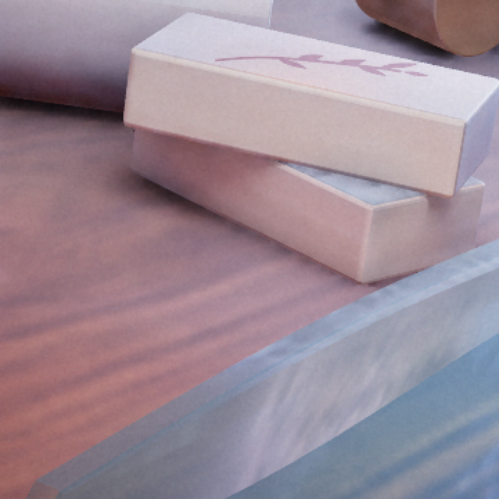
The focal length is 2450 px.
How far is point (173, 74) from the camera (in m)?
0.421
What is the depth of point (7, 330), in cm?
37.4
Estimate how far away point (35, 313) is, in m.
0.381
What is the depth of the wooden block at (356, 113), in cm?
42.5
